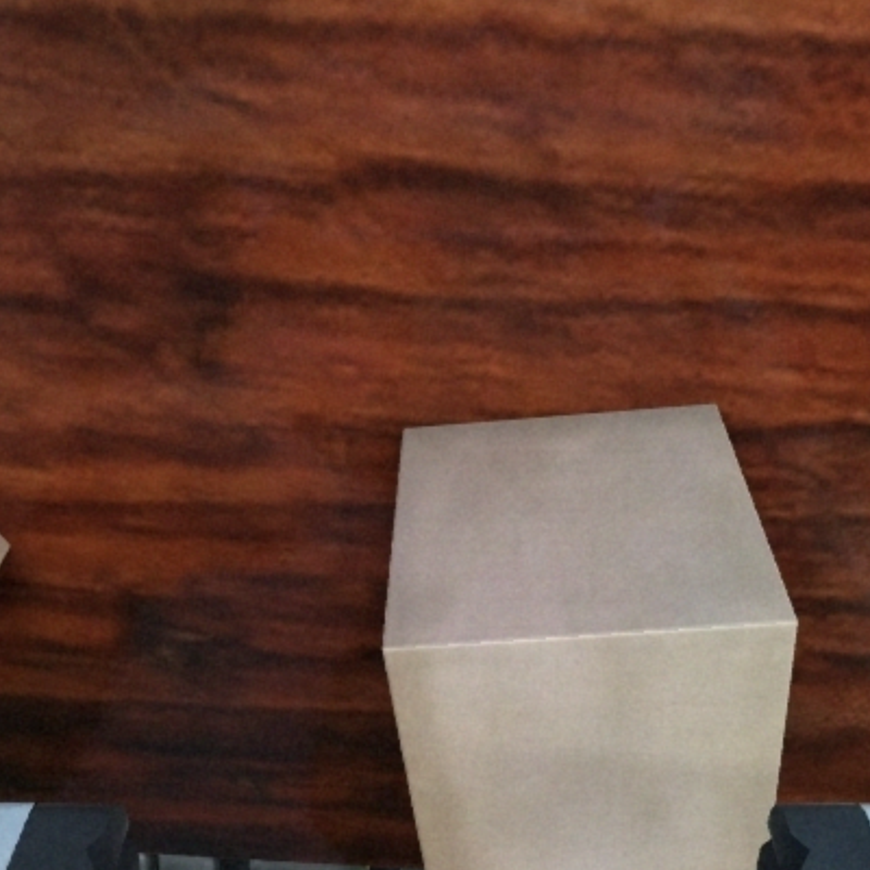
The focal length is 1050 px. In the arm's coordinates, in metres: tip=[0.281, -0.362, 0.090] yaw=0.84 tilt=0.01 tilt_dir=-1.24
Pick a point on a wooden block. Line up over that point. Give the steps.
Wooden block: at (568, 610)
Spot straight below the gripper: (450, 679)
Gap right in the picture ≈ 0.017 m
Gap up in the picture ≈ 0.008 m
Picture right, in the arm's axes = (cos(yaw), sin(yaw)) = (cos(0.84), sin(0.84)) = (0.667, 0.745)
Picture up, in the arm's axes = (-sin(yaw), cos(yaw)) = (-0.745, 0.667)
Move = gap right × picture right + gap up × picture up = 0.017 × (0.667, 0.745) + 0.008 × (-0.745, 0.667) = (0.005, 0.018) m
Goal = tip + move = (0.281, -0.362) + (0.005, 0.018) = (0.286, -0.344) m
Length of the move = √(0.005² + 0.018²) = 0.019 m
Lined up before the move (within 0.02 m)? 0.019 < 0.02, so yes
